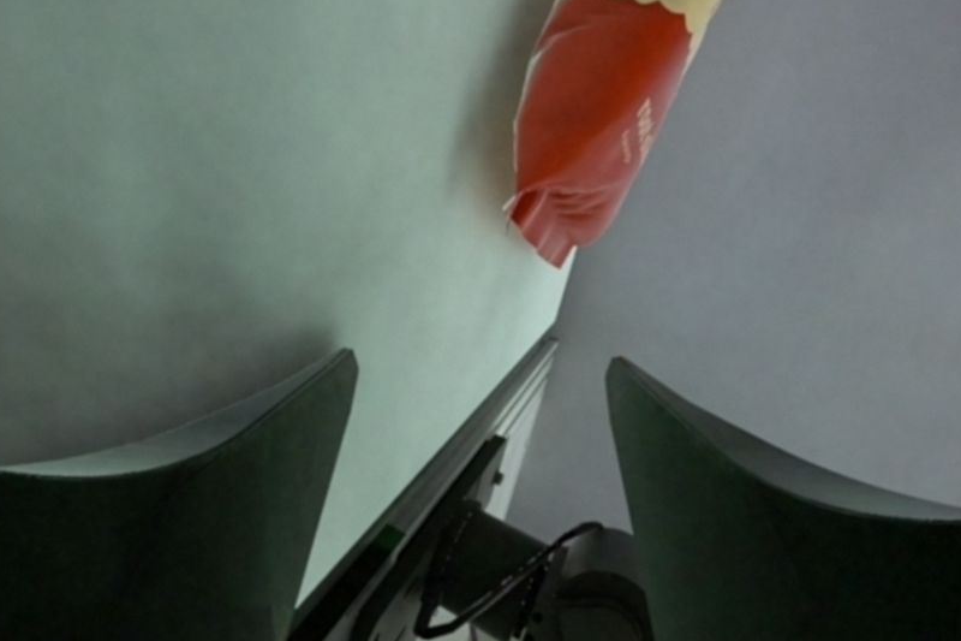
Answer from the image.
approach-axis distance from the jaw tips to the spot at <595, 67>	9.4 cm.
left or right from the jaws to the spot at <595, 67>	Right.
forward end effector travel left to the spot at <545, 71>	9.9 cm.
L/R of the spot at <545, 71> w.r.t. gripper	Right.
